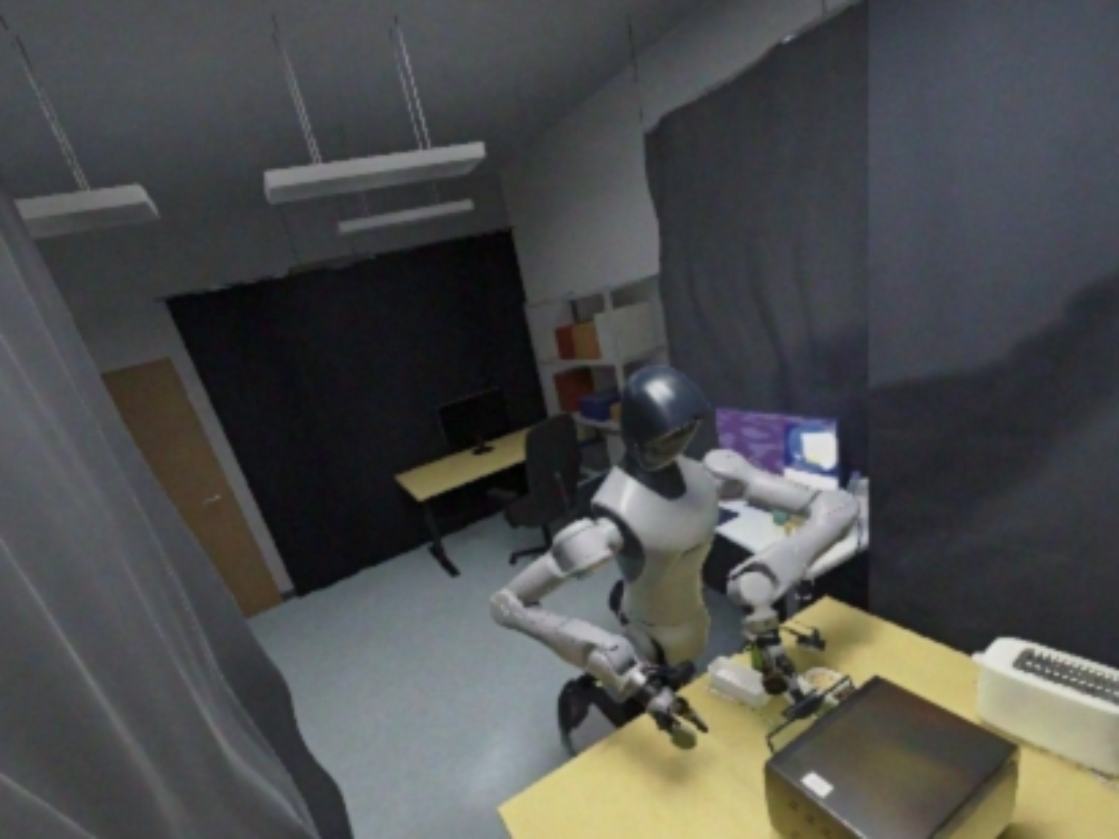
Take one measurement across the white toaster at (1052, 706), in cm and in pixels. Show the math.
Real span ≈ 19.2 cm
Edges: (1040, 745), (1069, 656)
Span in the image = √((1069 − 1040)² + (745 − 656)²) = 94 px
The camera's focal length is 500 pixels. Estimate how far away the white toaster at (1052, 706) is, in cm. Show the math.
Distance from the camera = focal length × real span ÷ span in the image = 500 × 19.2 ÷ 94 = 102.1 cm
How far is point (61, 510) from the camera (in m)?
0.66
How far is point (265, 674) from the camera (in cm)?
143.3
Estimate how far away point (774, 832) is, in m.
1.02
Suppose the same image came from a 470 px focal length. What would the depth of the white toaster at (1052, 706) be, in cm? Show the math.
Distance from the camera = focal length × real span ÷ span in the image = 470 × 19.2 ÷ 94 = 96.0 cm
